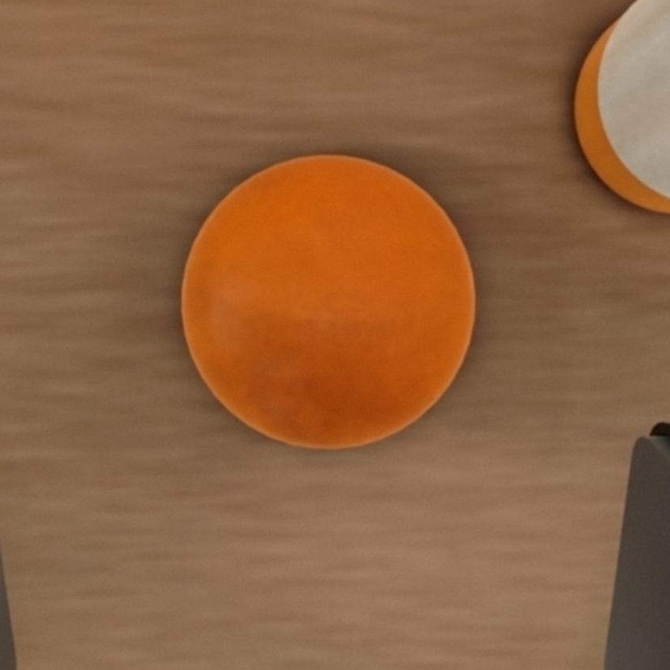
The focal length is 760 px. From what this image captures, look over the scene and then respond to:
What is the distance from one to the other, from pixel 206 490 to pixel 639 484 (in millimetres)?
102

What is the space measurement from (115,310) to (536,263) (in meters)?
0.087

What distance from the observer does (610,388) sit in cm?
15.7

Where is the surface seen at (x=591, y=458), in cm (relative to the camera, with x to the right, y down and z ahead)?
(5.3, 2.5, 15.8)

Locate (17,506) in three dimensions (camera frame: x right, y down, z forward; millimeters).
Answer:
(-66, 35, 156)

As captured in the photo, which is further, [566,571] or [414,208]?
[566,571]

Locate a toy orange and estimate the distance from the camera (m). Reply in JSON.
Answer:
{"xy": [301, 309], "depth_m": 0.107}

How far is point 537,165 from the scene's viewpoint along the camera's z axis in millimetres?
155

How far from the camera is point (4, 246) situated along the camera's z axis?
0.154 meters

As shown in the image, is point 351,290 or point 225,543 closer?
point 351,290

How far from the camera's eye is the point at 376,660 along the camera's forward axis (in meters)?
0.159

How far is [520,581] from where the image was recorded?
0.521 feet

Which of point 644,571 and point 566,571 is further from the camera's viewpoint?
point 566,571

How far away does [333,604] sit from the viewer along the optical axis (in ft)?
0.520

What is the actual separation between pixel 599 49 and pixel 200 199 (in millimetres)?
82

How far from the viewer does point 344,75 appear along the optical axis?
154 mm

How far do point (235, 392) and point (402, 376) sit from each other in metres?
0.026

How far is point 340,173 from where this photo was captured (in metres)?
0.116
